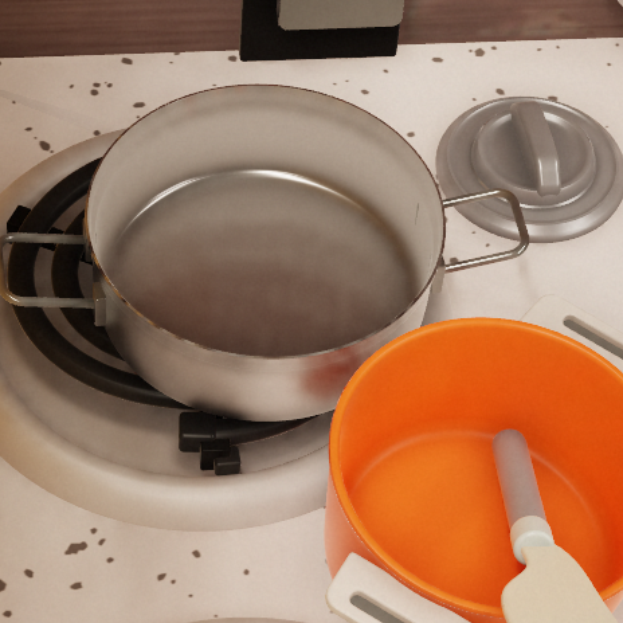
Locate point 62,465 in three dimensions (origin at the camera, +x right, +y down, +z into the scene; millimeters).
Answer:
(-64, 40, 622)

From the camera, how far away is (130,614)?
605 millimetres

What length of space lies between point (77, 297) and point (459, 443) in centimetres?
10.9

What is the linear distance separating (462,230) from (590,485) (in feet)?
0.329

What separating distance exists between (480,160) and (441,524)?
0.418 feet

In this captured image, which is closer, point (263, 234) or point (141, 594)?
point (141, 594)

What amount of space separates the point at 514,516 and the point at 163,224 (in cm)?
13.8

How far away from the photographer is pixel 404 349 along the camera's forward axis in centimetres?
59.7

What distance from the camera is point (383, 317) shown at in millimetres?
645

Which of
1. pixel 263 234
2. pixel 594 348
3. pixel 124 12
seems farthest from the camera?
pixel 124 12

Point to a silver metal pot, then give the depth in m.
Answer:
(322, 211), 0.666 m

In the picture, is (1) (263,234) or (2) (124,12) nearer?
(1) (263,234)

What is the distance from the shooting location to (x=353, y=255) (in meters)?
0.657

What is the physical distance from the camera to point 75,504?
623 mm

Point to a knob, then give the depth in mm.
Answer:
[586, 183], 696 mm

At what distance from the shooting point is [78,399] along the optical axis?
641 mm

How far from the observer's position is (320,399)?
2.017 ft

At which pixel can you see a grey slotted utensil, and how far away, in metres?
[353,6], 0.699 metres

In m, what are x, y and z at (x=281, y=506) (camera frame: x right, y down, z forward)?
(-0.008, 0.050, 0.622)

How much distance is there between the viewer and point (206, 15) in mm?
717
